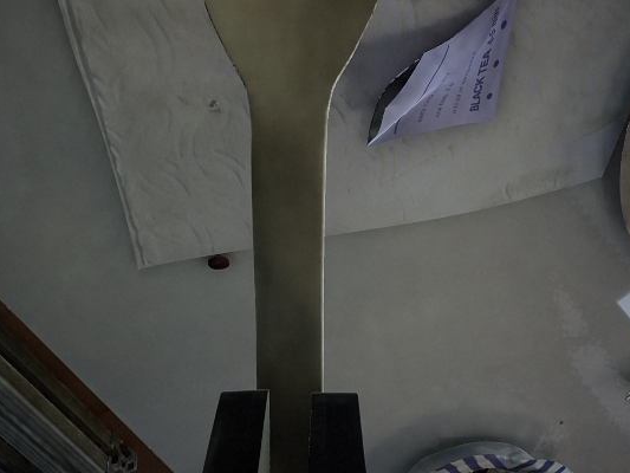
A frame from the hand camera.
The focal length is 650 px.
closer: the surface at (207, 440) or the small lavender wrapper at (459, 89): small lavender wrapper at (459, 89)
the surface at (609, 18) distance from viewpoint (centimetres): 29.2
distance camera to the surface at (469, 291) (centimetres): 38.4
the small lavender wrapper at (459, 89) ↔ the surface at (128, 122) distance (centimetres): 14.9
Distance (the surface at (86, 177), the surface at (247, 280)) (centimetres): 10.1
